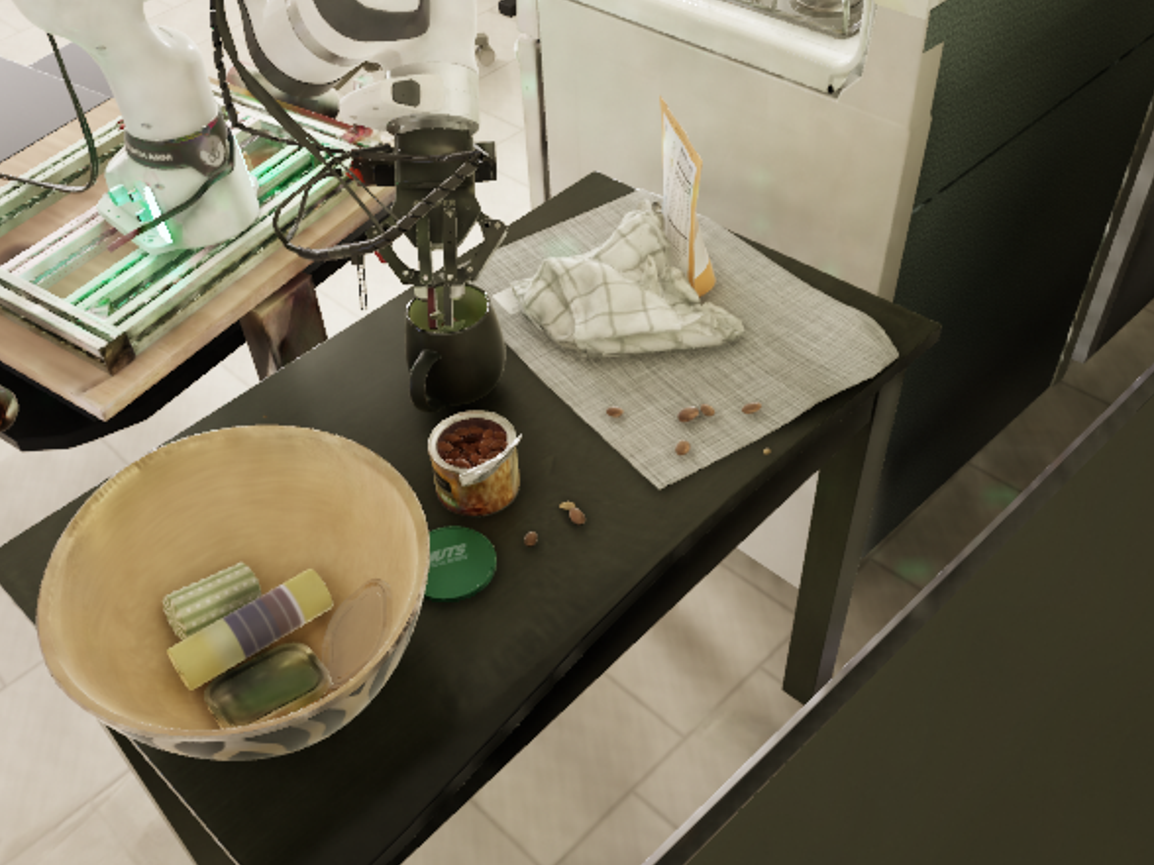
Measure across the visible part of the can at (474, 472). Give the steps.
Physical size ≈ 10.6 cm
Endpoints: (474, 410), (474, 517)
Size in pixels = 517 − 410 = 107 px
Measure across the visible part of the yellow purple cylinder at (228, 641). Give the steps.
Physical size ≈ 14.3 cm
Endpoints: (176, 671), (325, 586)
Size in pixels = √((325 − 176)² + (671 − 586)²) = 172 px
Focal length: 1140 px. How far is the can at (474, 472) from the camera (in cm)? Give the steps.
Depth = focal length × physical size ÷ size in pixels = 1140 × 10.6 ÷ 107 = 112.9 cm
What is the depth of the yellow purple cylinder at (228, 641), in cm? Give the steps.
Depth = focal length × physical size ÷ size in pixels = 1140 × 14.3 ÷ 172 = 94.8 cm
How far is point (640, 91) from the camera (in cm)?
154.3
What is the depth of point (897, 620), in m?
1.746
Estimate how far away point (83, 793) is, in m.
1.800
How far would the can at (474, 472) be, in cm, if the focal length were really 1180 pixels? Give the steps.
Depth = focal length × physical size ÷ size in pixels = 1180 × 10.6 ÷ 107 = 116.9 cm
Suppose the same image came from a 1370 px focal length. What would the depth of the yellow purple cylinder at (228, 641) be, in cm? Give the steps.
Depth = focal length × physical size ÷ size in pixels = 1370 × 14.3 ÷ 172 = 113.9 cm
